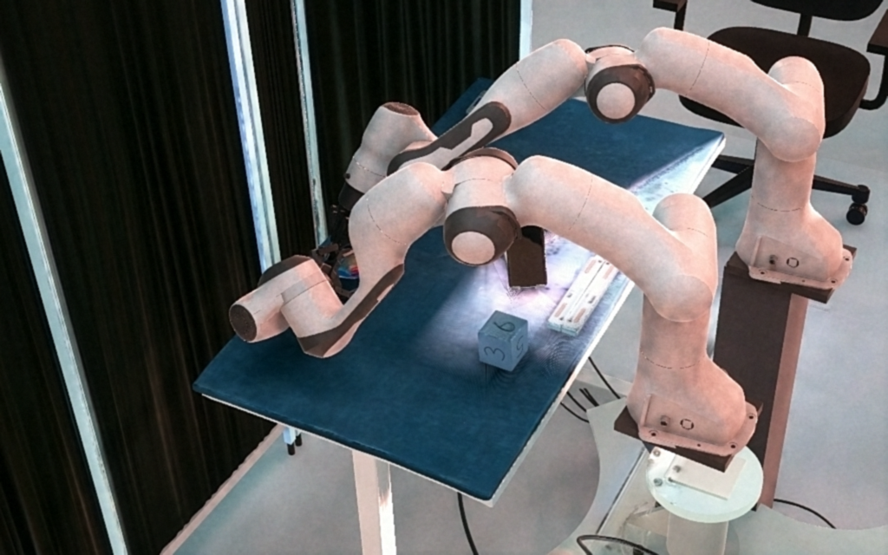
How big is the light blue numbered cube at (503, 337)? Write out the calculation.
Physical span ~ 9.8 cm
Edges: (494, 365), (511, 314)
Span in the image = sqrt((511 - 494)**2 + (365 - 314)**2) = 54 px
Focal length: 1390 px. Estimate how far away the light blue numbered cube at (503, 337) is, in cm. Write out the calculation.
Depth = focal length * physical span / span in the image = 1390 * 9.8 / 54 = 252.3 cm
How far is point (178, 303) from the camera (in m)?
2.805
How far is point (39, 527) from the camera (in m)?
2.564
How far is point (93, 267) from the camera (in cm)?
253.0
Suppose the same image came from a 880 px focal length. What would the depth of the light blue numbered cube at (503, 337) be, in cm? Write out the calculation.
Depth = focal length * physical span / span in the image = 880 * 9.8 / 54 = 159.7 cm
